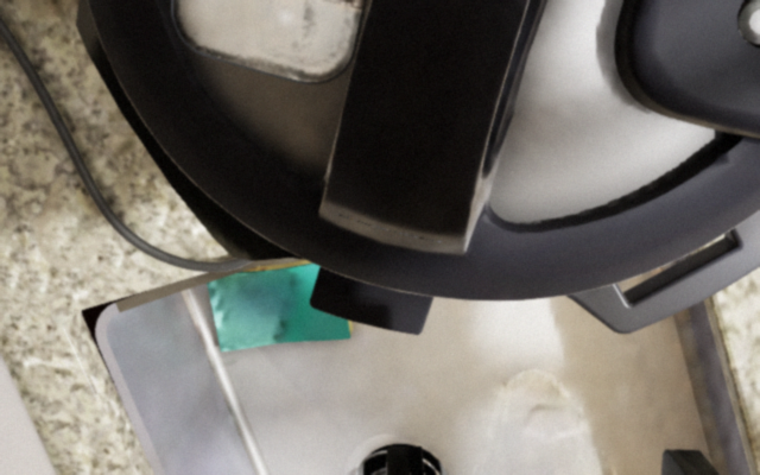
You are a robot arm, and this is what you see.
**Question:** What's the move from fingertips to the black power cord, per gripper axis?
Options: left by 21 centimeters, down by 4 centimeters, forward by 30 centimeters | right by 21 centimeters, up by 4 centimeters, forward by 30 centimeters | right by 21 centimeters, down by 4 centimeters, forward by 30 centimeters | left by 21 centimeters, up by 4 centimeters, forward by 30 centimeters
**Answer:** left by 21 centimeters, up by 4 centimeters, forward by 30 centimeters

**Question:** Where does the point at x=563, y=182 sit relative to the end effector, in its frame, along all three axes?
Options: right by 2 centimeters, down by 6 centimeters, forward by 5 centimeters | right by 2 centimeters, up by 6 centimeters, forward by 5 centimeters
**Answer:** right by 2 centimeters, up by 6 centimeters, forward by 5 centimeters

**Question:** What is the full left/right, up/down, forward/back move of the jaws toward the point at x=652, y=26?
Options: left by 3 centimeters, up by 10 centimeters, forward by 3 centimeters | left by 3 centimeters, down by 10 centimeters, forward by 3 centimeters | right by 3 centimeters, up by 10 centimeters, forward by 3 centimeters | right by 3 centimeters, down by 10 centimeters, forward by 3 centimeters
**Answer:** right by 3 centimeters, up by 10 centimeters, forward by 3 centimeters

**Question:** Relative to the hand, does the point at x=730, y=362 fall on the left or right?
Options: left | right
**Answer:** right

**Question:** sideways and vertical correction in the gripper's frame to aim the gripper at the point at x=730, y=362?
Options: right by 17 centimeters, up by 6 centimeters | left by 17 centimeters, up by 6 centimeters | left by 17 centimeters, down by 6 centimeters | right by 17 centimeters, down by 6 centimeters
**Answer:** right by 17 centimeters, down by 6 centimeters

